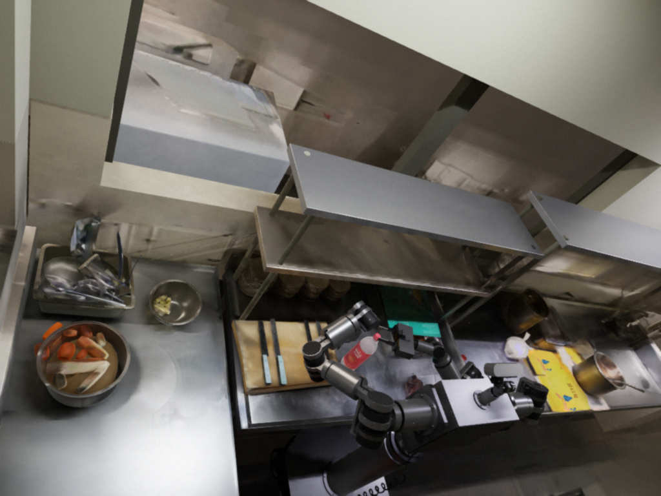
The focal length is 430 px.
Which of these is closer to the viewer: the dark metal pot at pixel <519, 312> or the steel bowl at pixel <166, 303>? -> Closer: the steel bowl
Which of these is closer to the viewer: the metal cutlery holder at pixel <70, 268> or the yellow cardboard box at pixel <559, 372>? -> Closer: the metal cutlery holder
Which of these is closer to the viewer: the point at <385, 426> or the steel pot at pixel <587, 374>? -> Closer: the point at <385, 426>
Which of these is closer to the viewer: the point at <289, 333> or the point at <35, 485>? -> Closer: the point at <35, 485>
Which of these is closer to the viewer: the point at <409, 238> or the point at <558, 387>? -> Closer: the point at <409, 238>
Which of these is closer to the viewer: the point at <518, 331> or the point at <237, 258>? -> Closer: the point at <237, 258>
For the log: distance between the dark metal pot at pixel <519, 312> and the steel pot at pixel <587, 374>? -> Estimated: 0.61 meters.
